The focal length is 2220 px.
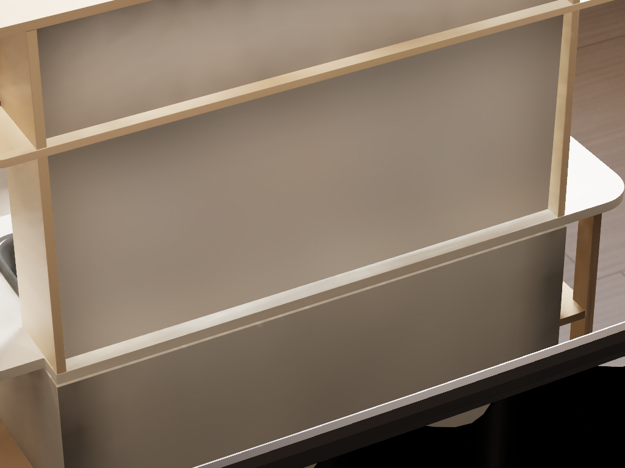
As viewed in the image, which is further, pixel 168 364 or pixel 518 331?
pixel 518 331

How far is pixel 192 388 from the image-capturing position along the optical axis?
2304 millimetres

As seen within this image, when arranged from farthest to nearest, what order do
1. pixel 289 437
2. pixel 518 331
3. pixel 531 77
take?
pixel 518 331, pixel 531 77, pixel 289 437

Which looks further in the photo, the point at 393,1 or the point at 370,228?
the point at 370,228

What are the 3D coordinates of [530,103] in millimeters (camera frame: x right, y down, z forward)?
(231, -138, 2361)

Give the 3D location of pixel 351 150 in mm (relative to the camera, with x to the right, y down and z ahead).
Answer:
(40, -85, 2276)

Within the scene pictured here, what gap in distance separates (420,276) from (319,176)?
0.186m

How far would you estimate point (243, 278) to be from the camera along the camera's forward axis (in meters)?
2.294

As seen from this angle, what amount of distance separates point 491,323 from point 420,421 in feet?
3.565

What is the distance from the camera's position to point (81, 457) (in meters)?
2.279

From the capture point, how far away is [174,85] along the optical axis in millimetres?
2122

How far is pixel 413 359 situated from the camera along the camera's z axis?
2.440 metres

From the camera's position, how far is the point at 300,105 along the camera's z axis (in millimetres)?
2214

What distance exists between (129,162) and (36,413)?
1.056 feet

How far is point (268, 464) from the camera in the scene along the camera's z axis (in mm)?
1350

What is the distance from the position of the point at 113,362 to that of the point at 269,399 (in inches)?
8.02

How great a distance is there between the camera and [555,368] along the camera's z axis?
143.0cm

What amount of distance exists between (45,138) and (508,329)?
0.661 meters

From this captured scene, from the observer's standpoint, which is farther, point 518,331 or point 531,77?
point 518,331

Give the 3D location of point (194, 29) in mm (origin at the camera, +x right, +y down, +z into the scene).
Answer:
(-112, -193, 2101)

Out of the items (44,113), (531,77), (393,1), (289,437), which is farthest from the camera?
(531,77)

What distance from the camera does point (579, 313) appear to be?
8.575ft

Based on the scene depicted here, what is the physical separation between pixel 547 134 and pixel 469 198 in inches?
4.28
